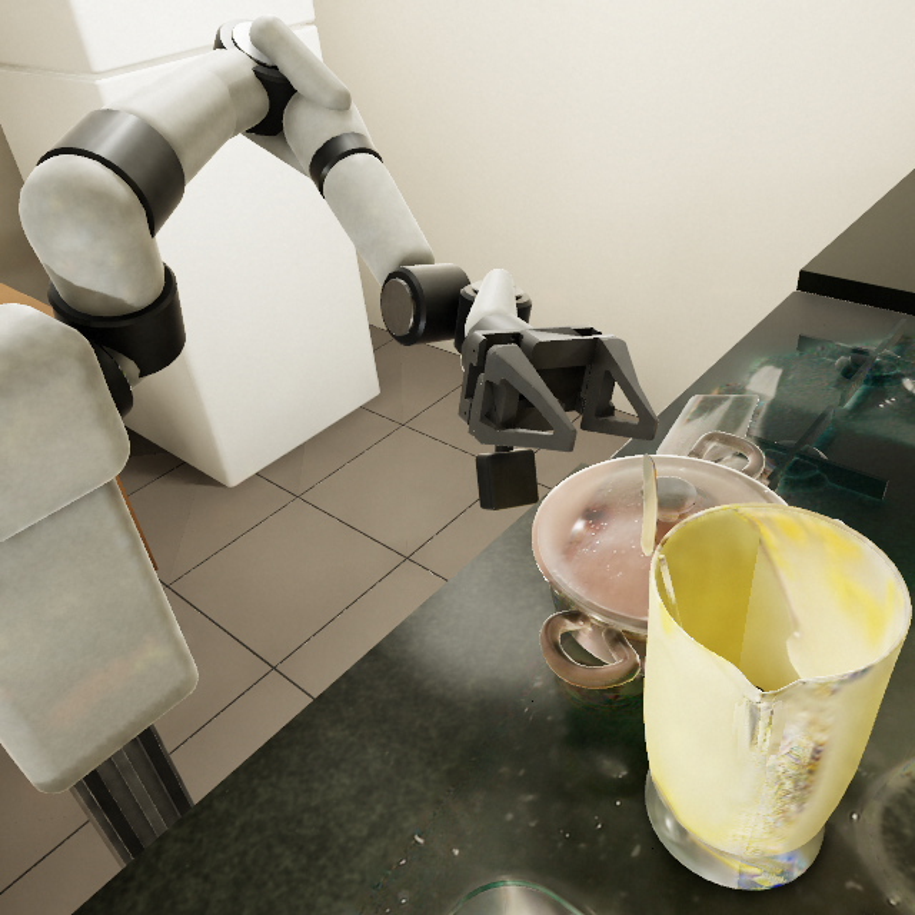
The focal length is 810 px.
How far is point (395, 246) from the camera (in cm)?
66.7
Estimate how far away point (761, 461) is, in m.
0.775
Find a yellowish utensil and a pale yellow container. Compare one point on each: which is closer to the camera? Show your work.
Yellowish utensil: pixel (645, 542), depth ≈ 46.8 cm
Pale yellow container: pixel (755, 735), depth ≈ 42.2 cm
Compare the depths: 42.2 < 46.8
Closer: pale yellow container
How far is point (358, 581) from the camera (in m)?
2.085
